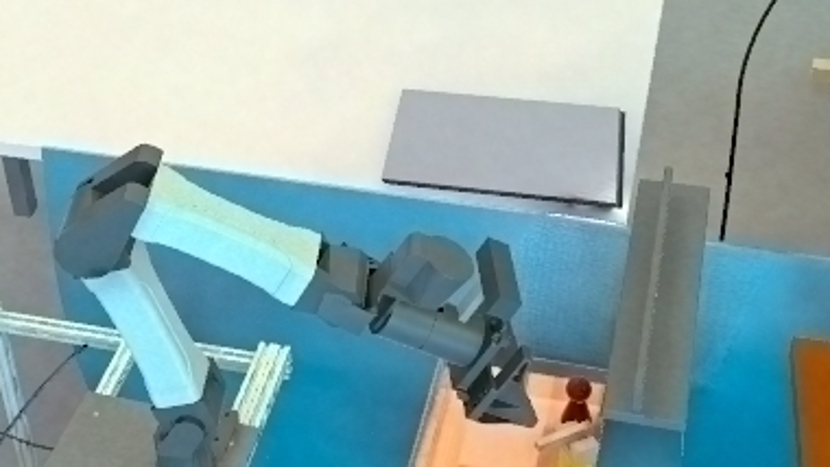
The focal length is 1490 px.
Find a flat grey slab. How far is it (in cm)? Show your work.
Position in the image: (558, 171)
Edge pixels: (391, 135), (624, 158)
Span in the image = √((624 - 391)² + (158 - 135)²) = 234 px
True span ≈ 30.8 cm
Distance from the camera = focal length × true span / span in the image = 1490 × 30.8 / 234 = 196.1 cm
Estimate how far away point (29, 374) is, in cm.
274.4
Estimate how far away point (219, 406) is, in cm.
163.0
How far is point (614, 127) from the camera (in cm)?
200.8
